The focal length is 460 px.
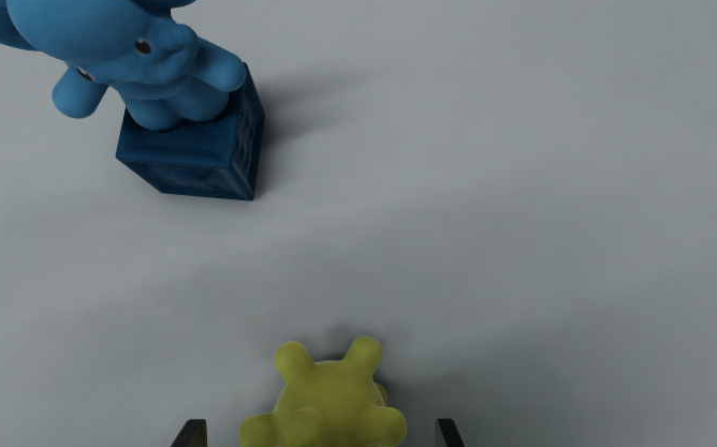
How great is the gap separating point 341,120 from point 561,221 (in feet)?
0.449

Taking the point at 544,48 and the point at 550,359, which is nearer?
the point at 550,359

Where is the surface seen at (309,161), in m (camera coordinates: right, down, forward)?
(-0.028, -0.036, 0.267)

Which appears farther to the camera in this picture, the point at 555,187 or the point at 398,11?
the point at 398,11

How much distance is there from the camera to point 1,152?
0.265m

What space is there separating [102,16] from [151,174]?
109 millimetres

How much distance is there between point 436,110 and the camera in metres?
0.276

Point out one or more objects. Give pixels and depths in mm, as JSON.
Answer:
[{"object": "yellow spiky toy", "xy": [341, 426], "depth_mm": 182}, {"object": "light blue toy", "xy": [48, 10], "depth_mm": 130}]

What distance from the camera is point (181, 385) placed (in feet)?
0.776

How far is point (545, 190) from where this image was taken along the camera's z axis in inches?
10.42

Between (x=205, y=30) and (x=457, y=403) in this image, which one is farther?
(x=205, y=30)

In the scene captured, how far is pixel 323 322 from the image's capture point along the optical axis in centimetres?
24.5

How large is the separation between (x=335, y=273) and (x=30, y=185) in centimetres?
18.2

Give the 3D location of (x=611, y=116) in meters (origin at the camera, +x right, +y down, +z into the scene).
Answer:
(0.148, -0.063, 0.276)

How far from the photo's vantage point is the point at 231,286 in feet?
0.817

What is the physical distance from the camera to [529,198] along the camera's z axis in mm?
263

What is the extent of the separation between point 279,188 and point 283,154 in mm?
20

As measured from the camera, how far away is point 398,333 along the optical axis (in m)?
0.245
